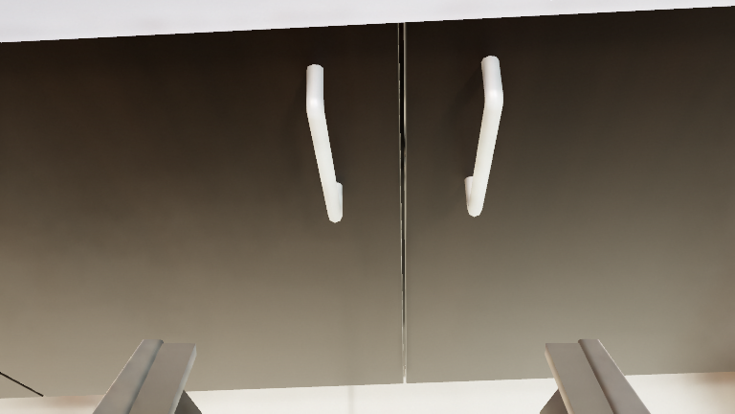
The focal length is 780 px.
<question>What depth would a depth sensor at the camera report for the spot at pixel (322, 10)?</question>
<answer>about 308 millimeters</answer>
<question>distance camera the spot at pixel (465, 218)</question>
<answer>about 538 millimeters</answer>
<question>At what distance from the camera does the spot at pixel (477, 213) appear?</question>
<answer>about 469 millimeters</answer>
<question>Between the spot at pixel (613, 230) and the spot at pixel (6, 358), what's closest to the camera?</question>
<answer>the spot at pixel (613, 230)</answer>
